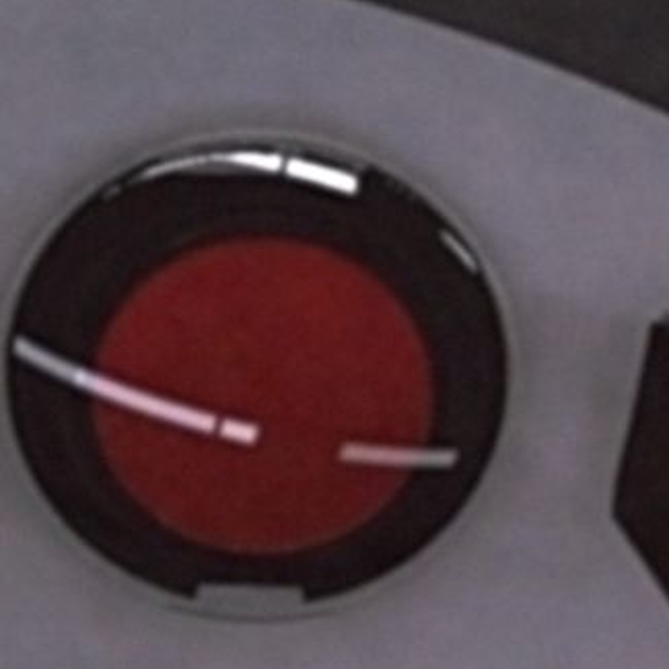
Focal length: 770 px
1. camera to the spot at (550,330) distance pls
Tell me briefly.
About 95 mm.
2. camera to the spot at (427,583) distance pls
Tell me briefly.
About 106 mm.
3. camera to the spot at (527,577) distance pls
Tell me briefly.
About 107 mm.
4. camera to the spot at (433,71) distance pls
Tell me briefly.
About 84 mm.
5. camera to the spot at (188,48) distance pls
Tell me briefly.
About 81 mm.
